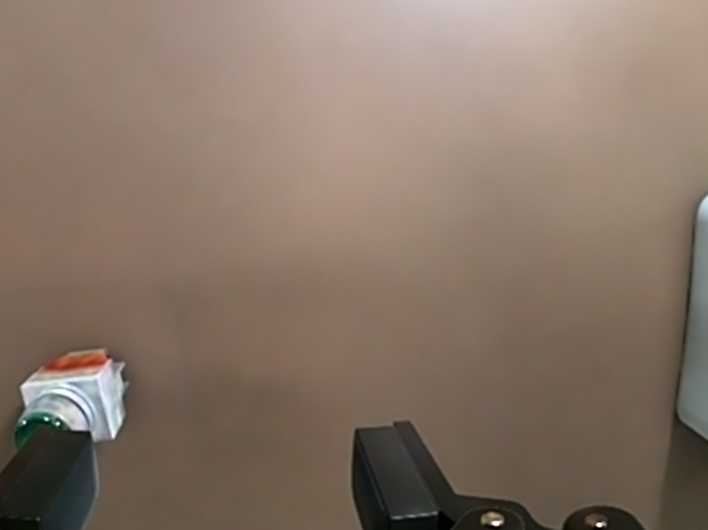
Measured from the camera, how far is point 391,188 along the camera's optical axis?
11.79 inches

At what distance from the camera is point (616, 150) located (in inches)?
12.38

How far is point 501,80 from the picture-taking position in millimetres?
299

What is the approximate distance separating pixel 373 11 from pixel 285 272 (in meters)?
0.133

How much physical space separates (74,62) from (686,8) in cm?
33.5

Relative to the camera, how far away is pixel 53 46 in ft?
0.865

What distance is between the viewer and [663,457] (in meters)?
0.353

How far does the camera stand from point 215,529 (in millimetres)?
317

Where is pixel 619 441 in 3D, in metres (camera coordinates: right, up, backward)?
(0.158, -0.107, -0.345)

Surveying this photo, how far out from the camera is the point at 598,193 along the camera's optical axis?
0.317 metres

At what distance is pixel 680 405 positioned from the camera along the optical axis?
339mm

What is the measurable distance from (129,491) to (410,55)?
0.266m

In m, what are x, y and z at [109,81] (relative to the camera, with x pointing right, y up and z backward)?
(-0.115, 0.085, -0.271)

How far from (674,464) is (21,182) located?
41.1 centimetres

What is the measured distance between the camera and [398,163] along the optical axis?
298mm

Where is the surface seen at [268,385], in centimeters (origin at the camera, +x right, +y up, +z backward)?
(-4.2, -6.0, -30.7)

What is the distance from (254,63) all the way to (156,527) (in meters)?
0.248
